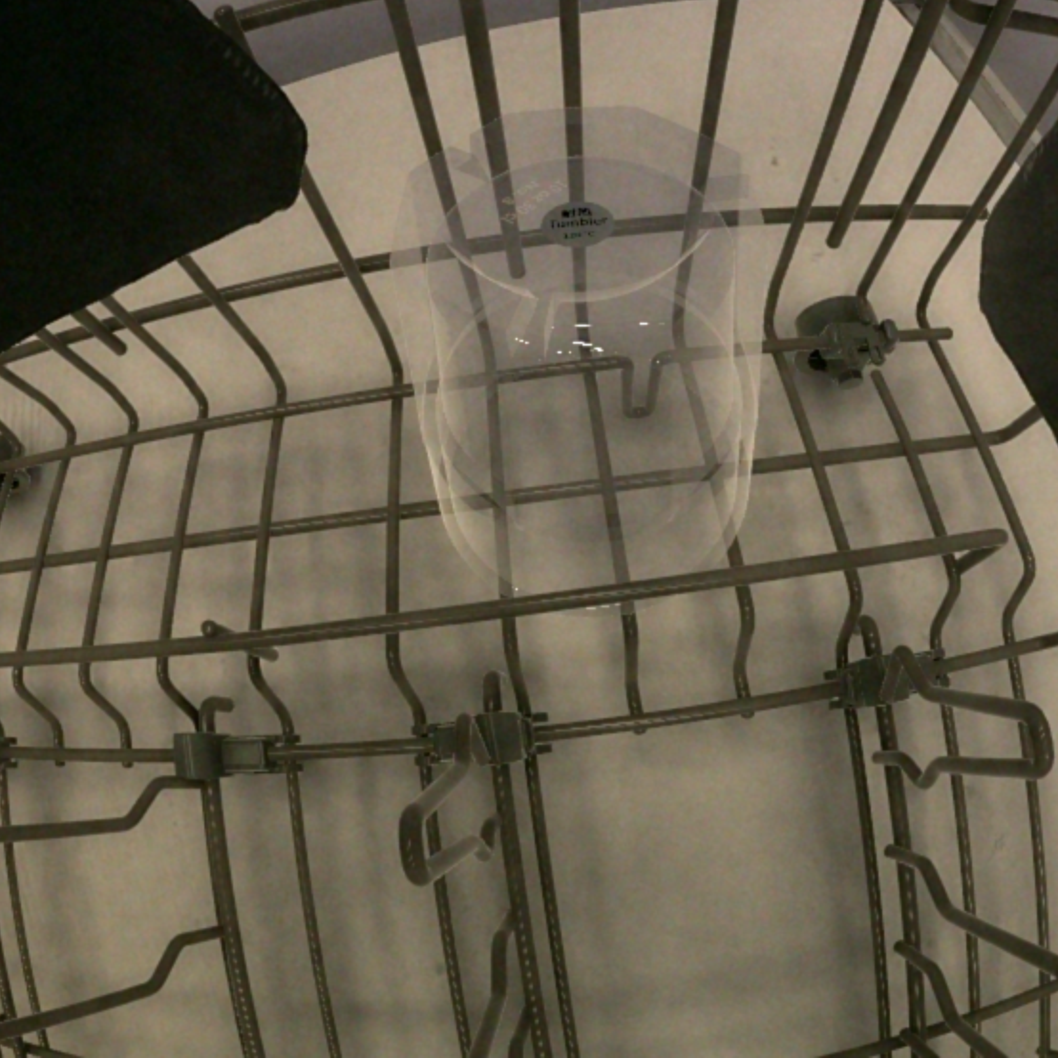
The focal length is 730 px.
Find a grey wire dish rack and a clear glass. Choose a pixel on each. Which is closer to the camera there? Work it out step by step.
Grey wire dish rack: pixel (825, 335), depth ~ 21.5 cm
Clear glass: pixel (596, 342), depth ~ 10.4 cm
Compare the depths: 10.4 < 21.5
Closer to the camera: clear glass
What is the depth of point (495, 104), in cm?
12.6
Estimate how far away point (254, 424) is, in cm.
25.3
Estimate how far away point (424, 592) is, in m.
0.234
